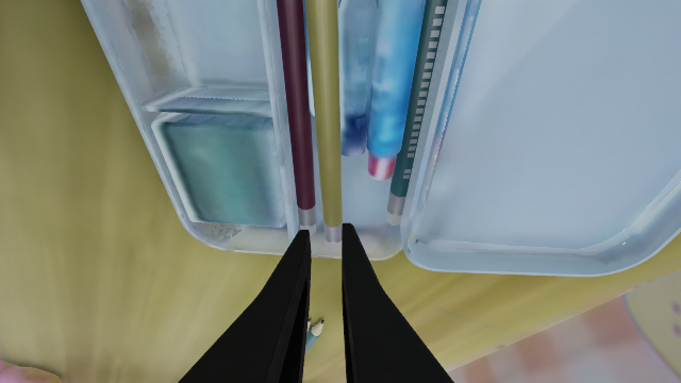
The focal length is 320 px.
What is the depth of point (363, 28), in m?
0.08
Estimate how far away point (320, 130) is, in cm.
9.6
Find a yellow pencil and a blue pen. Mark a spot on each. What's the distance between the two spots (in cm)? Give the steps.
Yellow pencil: pixel (331, 154), depth ~ 10.1 cm
Blue pen: pixel (392, 65), depth ~ 8.4 cm
Offset in the image plane ~ 2.7 cm
Depth offset = 10.1 - 8.4 = 1.7 cm
Distance = sqrt(offset in the image plane**2 + depth offset**2) = sqrt(2.7**2 + 1.7**2) = 3.2 cm
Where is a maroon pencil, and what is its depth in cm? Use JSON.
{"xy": [288, 26], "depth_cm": 8.4}
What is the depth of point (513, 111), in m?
0.10
